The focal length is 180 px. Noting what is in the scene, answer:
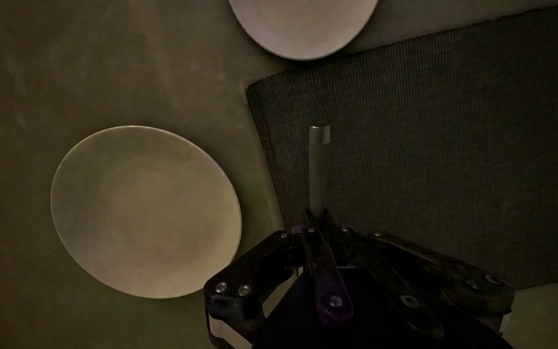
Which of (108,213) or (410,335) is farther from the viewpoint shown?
(108,213)

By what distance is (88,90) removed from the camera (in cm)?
18.9

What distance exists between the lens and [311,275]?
0.078 m

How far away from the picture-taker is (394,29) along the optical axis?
18.2cm

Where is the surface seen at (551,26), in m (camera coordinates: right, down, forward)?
(0.267, -0.145, 0.180)

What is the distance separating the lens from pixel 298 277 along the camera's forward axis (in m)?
0.086

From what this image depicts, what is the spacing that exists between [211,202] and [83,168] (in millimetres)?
132

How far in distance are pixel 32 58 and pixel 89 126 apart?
0.077 metres

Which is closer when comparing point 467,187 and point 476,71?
point 476,71

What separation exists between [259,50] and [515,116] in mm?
282

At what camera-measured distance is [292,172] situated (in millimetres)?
207

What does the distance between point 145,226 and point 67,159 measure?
9.6 cm

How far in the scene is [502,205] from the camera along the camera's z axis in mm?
221

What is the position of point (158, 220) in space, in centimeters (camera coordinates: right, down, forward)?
(-13.6, 5.2, 20.8)

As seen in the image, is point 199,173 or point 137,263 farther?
point 137,263

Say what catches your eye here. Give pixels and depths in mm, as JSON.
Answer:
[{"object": "large white plate", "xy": [174, 193], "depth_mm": 203}]

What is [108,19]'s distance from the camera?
176 mm

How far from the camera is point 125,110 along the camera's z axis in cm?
19.4
